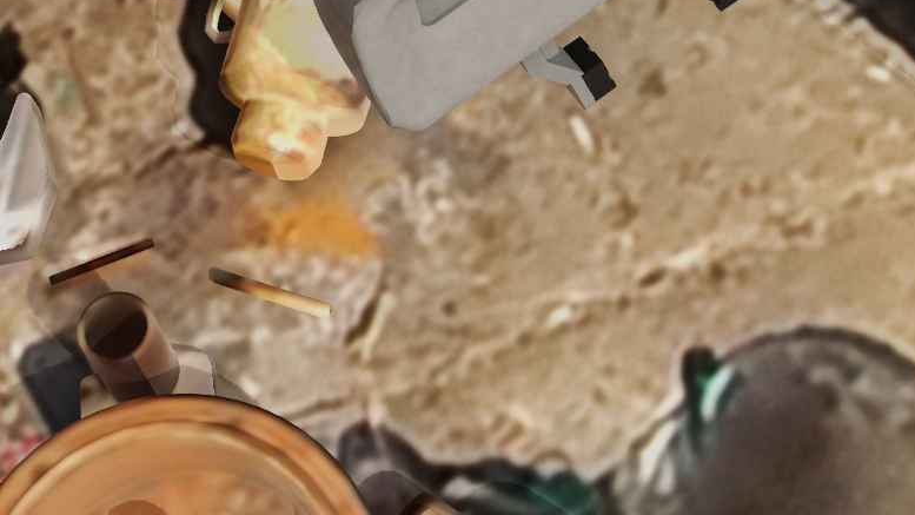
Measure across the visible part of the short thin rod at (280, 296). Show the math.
Real span ~ 4.9 cm
Edge pixels: (213, 274), (330, 312)
Span in the image = sqrt((330 - 213)**2 + (312 - 274)**2) = 123 px
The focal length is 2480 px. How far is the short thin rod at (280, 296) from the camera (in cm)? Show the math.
Depth = focal length * real span / span in the image = 2480 * 4.9 / 123 = 98.8 cm
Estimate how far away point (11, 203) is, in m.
0.957
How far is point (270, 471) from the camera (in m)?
0.879
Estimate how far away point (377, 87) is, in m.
0.835
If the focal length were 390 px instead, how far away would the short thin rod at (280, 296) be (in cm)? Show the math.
Depth = focal length * real span / span in the image = 390 * 4.9 / 123 = 15.5 cm
